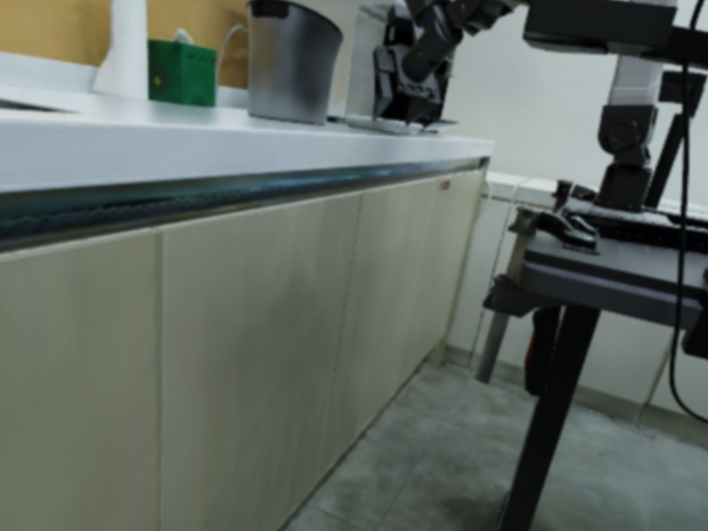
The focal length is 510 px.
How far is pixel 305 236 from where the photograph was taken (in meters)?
0.748

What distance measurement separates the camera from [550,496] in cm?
135.3

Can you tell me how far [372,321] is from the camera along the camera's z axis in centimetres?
112.4

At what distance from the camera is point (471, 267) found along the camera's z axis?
191.1 centimetres

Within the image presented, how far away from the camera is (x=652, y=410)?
1.786 m

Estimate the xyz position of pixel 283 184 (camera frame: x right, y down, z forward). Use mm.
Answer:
(-103, -99, 703)

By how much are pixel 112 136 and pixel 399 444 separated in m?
1.295

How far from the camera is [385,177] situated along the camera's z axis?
1048mm

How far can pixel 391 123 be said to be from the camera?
1050 millimetres

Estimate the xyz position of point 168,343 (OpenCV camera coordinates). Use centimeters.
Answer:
(-20.0, 8.9, 52.1)

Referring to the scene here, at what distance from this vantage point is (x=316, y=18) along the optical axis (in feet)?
2.871
